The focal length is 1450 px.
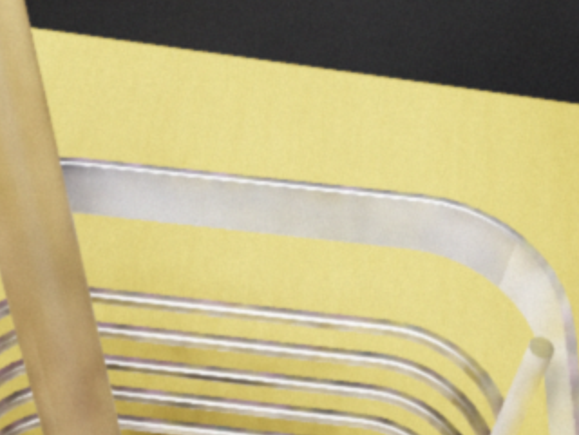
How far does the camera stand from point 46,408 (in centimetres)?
17.2

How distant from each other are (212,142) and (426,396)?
74 mm

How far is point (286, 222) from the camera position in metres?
0.185

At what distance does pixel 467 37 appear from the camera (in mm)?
575

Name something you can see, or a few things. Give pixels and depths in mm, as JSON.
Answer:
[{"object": "wooden handled utensil", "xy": [28, 222], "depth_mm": 166}]

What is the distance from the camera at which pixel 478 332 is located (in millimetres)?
298

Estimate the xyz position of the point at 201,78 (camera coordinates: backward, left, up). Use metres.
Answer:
(-0.332, 0.020, 0.032)

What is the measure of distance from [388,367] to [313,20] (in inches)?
14.47

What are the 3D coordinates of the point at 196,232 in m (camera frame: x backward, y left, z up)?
(-0.305, 0.020, -0.003)

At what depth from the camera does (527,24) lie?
57.1cm

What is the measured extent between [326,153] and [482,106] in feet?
0.131

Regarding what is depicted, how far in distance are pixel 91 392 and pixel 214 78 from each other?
0.169 m

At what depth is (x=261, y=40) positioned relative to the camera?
22.47 inches

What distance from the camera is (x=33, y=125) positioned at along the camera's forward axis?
16.5 cm

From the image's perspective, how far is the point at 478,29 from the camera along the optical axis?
1.876 feet
